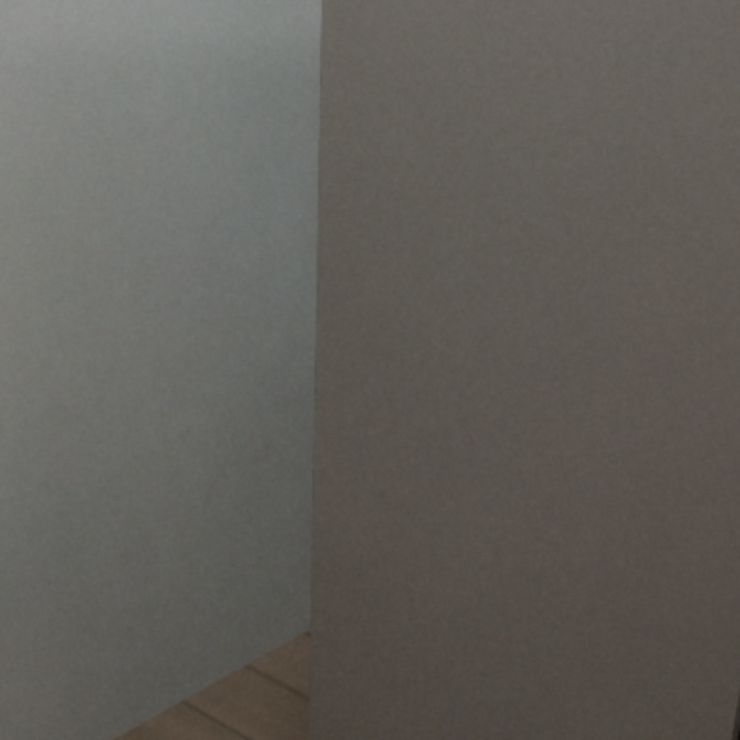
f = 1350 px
So how far away from us is the spot at pixel [100, 437] in this picture? A rough figure will do.
About 7 ft.

Camera-to-spot at pixel [204, 545] range? A rough figure will do.
Somewhere near 8 ft.

Which is closer to where the photo was taken from, the spot at pixel [127, 631] or the spot at pixel [42, 230]?
The spot at pixel [42, 230] sits closer.

Checking: how far is the spot at pixel [70, 347] from the spot at pixel [127, 631]? A rough figure will do.
About 2 ft apart.

what is distance of the spot at pixel [226, 241] to the camera
A rough figure will do.
7 ft, roughly.

Range to the spot at pixel [275, 125]? A rough figure will do.
I'd say 7 ft.

